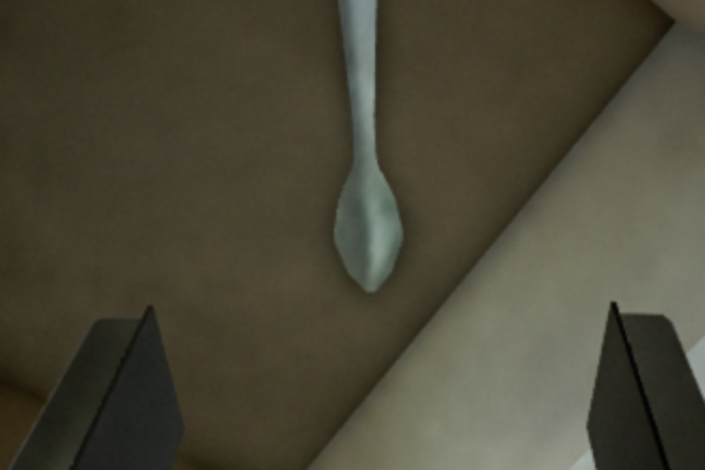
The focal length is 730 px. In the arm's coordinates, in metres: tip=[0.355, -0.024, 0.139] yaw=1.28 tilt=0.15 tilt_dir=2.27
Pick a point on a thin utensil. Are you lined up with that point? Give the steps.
Thin utensil: at (371, 251)
Where the gripper would land: (361, 64)
Error right in the image ≈ 0.003 m
Error up in the image ≈ -0.068 m
Image right, in the arm's axes = (cos(yaw), sin(yaw)) = (cos(1.28), sin(1.28)) = (0.287, 0.958)
Image up, in the arm's axes = (-sin(yaw), cos(yaw)) = (-0.958, 0.287)
Move = error right · image right + error up · image up = 0.003 · (0.287, 0.958) + (-0.068) · (-0.958, 0.287) = (0.066, -0.017) m
Goal = tip + move = (0.355, -0.024) + (0.066, -0.017) = (0.421, -0.041) m
Length of the move = √(0.066² + (-0.017)²) = 0.068 m
Lined up (within 0.02 m)? 0.068 ≥ 0.02, so no
